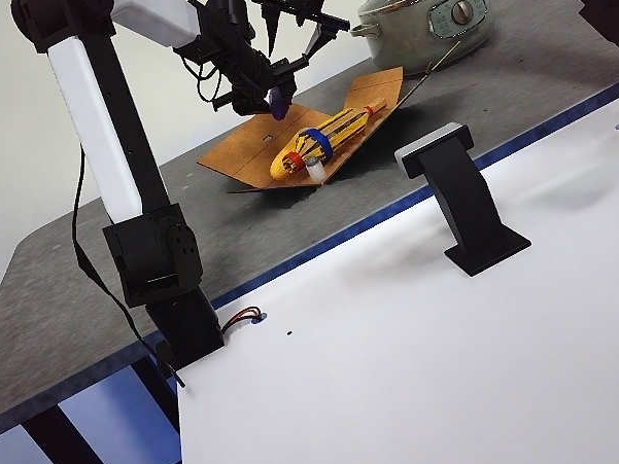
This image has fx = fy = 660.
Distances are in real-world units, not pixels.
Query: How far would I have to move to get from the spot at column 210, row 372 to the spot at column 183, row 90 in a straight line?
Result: ~944mm
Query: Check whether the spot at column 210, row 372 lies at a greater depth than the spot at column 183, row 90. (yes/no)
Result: No
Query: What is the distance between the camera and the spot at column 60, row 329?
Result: ~935mm
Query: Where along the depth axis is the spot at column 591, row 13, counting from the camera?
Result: ~732mm
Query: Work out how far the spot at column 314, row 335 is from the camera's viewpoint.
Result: ~646mm
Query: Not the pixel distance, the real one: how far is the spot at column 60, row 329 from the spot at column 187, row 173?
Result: ~507mm
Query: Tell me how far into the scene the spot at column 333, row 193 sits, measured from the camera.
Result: ~943mm
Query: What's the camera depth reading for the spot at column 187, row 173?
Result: ~1357mm
